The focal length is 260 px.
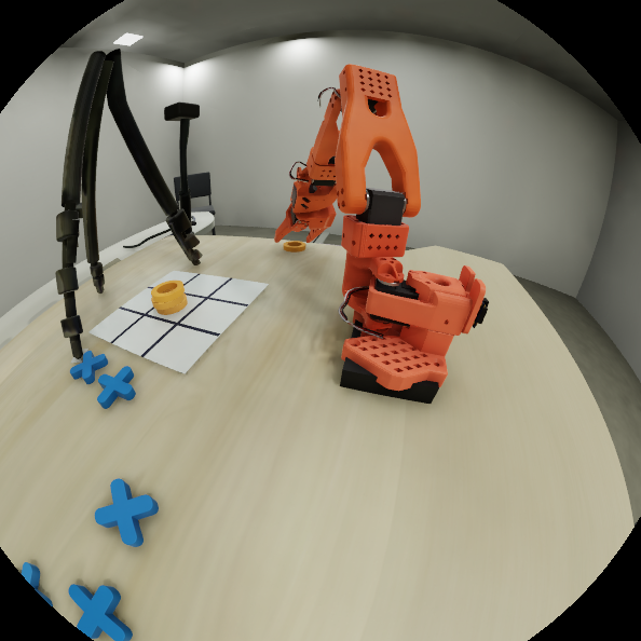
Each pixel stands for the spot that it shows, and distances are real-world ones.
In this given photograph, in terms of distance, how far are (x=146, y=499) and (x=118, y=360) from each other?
16.1cm

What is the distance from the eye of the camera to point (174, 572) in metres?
0.078

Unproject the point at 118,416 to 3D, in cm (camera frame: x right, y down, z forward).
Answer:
(-16.5, 7.7, 15.8)

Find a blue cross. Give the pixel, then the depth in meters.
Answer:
(89, 370), 0.179 meters

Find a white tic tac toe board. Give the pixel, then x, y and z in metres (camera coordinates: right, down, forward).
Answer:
[146,328], at (-0.198, 0.008, 0.251)

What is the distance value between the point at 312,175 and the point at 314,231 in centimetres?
14.9

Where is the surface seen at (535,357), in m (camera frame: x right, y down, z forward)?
(0.272, 0.044, 0.249)

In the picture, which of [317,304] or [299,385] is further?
[317,304]

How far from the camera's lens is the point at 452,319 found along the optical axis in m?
0.181

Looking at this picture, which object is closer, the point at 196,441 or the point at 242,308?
the point at 196,441

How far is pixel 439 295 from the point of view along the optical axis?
17.6 cm

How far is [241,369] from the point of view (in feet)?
0.713

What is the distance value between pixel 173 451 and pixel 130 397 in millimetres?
69

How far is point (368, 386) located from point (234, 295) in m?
0.207

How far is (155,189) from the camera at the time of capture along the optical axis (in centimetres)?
28.8

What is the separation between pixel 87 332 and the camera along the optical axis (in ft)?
0.784

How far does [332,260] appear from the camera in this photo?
0.435 meters

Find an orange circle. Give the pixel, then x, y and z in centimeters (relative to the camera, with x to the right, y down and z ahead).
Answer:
[161,286], at (-19.6, -4.4, 27.9)

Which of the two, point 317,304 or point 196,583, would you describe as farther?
point 317,304

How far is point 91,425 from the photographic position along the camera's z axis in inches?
5.65
